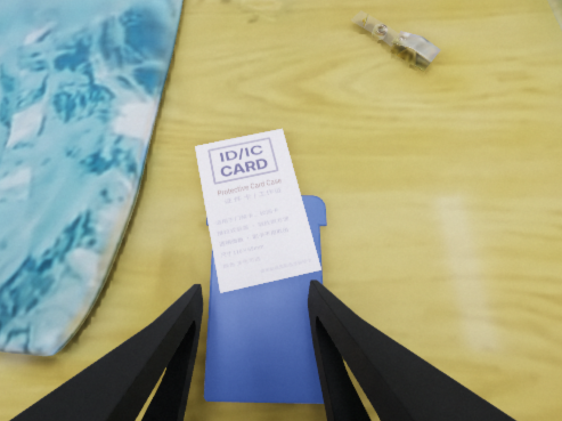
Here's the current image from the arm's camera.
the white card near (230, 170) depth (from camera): 14.4 cm
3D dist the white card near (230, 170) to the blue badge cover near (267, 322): 8.4 cm
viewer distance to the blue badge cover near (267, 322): 12.7 cm
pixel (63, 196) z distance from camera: 12.6 cm
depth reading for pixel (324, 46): 17.8 cm
